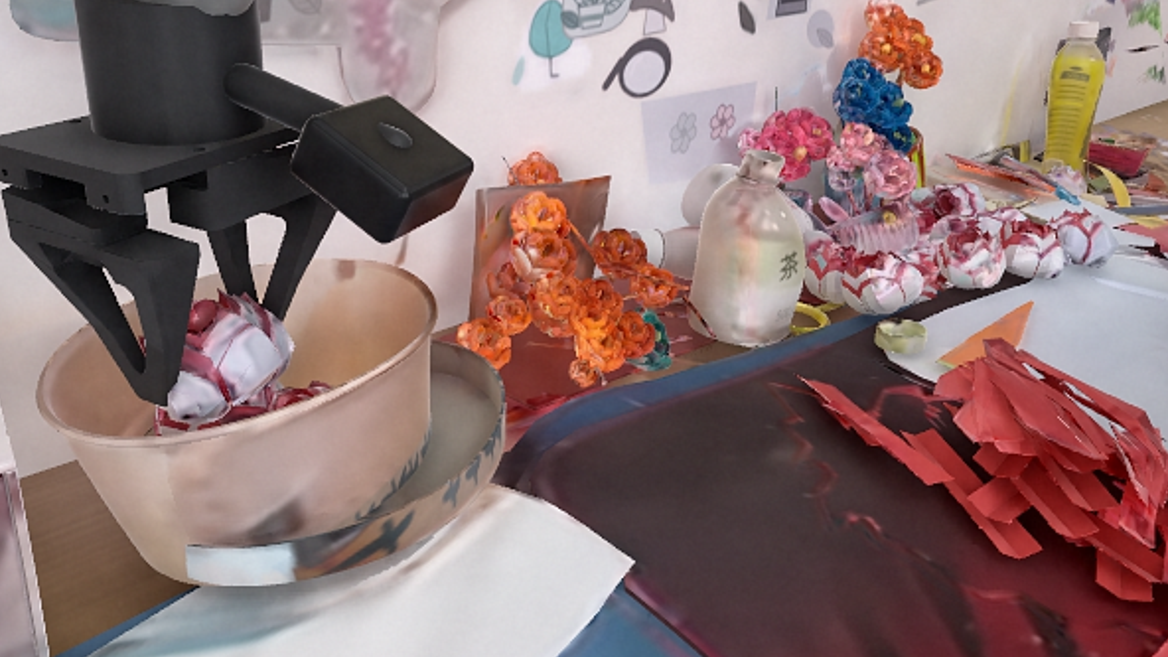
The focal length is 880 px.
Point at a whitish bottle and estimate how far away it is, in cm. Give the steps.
Pixel: (766, 271)
Opposite edges: (737, 344), (768, 152)
Span in pixels = sqrt((768 - 737)^2 + (344 - 152)^2) = 194 px
Physical span ≈ 13.0 cm
Distance from the camera = focal length * physical span / span in pixels = 880 * 13.0 / 194 = 59.0 cm
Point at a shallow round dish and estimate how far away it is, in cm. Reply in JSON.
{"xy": [452, 446], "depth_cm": 40.2}
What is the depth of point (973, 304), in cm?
63.8
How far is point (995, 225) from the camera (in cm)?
74.4
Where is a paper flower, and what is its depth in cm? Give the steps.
Pixel: (212, 360)
Opposite edges: (214, 421), (251, 298)
Span in pixels = sqrt((251 - 214)^2 + (421 - 298)^2) = 128 px
Physical span ≈ 5.3 cm
Distance from the camera = focal length * physical span / span in pixels = 880 * 5.3 / 128 = 36.4 cm
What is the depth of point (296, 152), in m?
0.271
